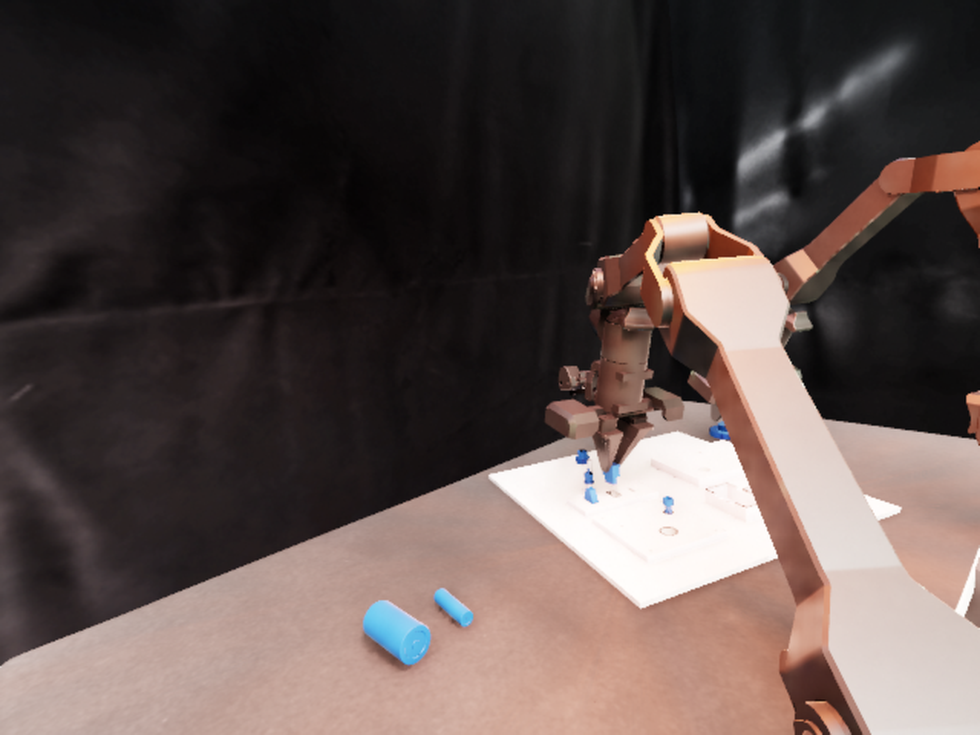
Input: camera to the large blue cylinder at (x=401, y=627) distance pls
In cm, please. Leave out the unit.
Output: 44.9
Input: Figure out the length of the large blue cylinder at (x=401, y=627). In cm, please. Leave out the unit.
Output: 6.5
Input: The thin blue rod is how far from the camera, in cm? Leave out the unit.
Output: 50.1
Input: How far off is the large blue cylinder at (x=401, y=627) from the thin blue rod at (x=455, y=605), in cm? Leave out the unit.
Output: 6.7
